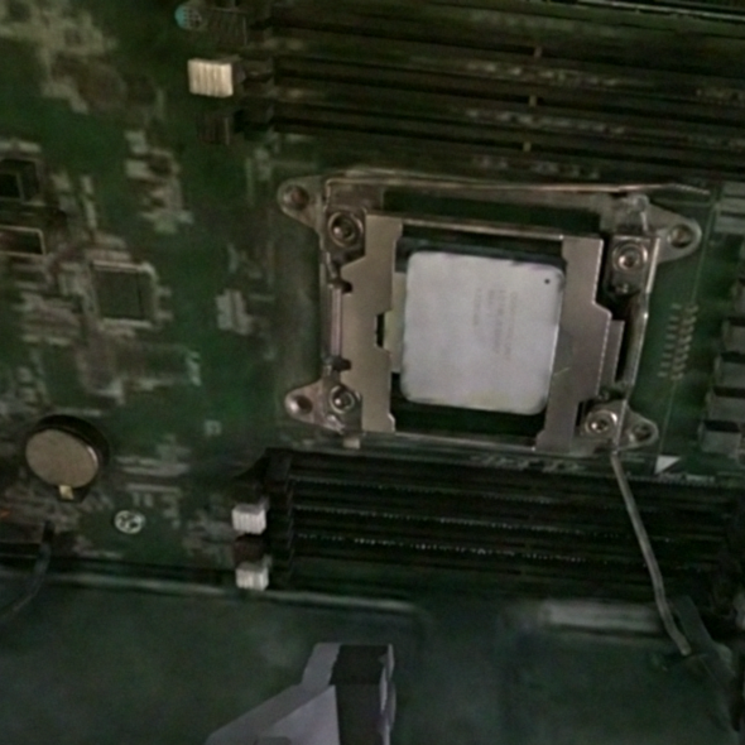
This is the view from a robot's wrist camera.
How should I move — left/right, up/down — so the gripper aims at the point at column 662, row 100?
1. right 24 mm, up 108 mm
2. left 24 mm, down 108 mm
3. left 24 mm, up 108 mm
4. right 24 mm, down 108 mm
=> 1.
The gripper should point straight at the point at column 534, row 402. How far must it move in each in-plane direction?
1. left 4 mm, up 34 mm
2. left 4 mm, down 34 mm
=> 1.
Please say if the point at column 287, row 106 is on the left or right of the tool.
1. right
2. left
=> 2.
how far ahead along the gripper direction is the point at column 287, row 106
1. 136 mm
2. 66 mm
3. 282 mm
=> 2.
Work out whether, in its camera frame, the gripper shifts up or down to point straight at the point at column 287, row 106.
1. up
2. down
=> 1.
How far in front of the tool tip does the point at column 534, row 402 sit along the gripper's axis, ignoring sideways offset?
1. 77 mm
2. 41 mm
=> 1.
